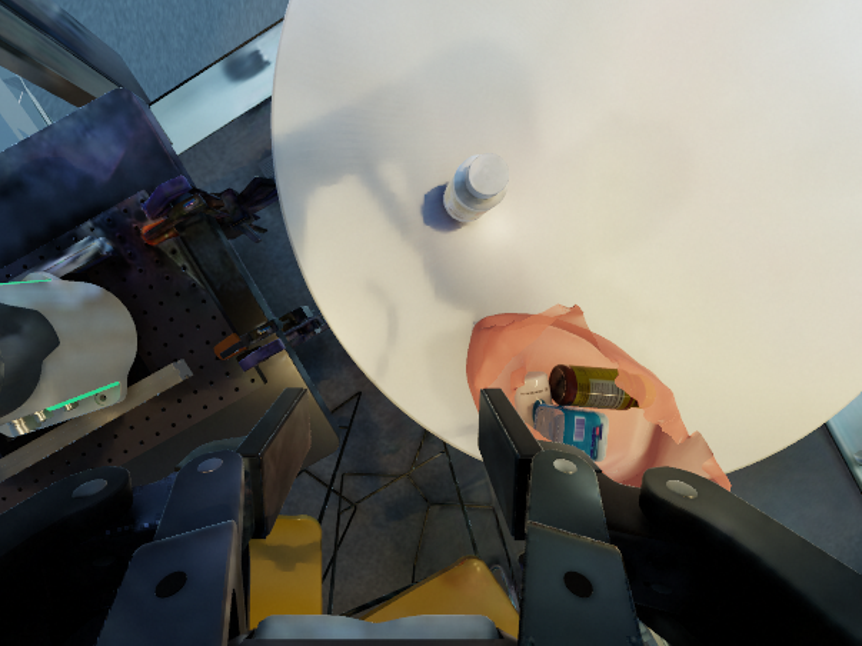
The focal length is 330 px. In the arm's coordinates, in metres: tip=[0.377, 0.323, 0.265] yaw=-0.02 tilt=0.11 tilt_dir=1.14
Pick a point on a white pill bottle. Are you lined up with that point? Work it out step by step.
White pill bottle: pixel (459, 205)
Where the gripper would land: (390, 318)
Gap right in the picture ≈ 0.073 m
Gap up in the picture ≈ 0.125 m
Picture right, in the arm's axes = (cos(yaw), sin(yaw)) = (cos(-0.02), sin(-0.02)) = (1.000, -0.020)
Picture up, in the arm's axes = (-sin(yaw), cos(yaw)) = (0.020, 1.000)
Move = gap right × picture right + gap up × picture up = 0.073 × (1.000, -0.020) + 0.125 × (0.020, 1.000) = (0.075, 0.124) m
Target = tip + move = (0.377, 0.323) + (0.075, 0.124) = (0.452, 0.447) m
Distance to move = √(0.075² + 0.124²) = 0.145 m
Lined up (within 0.02 m)? 0.145 ≥ 0.02, so no
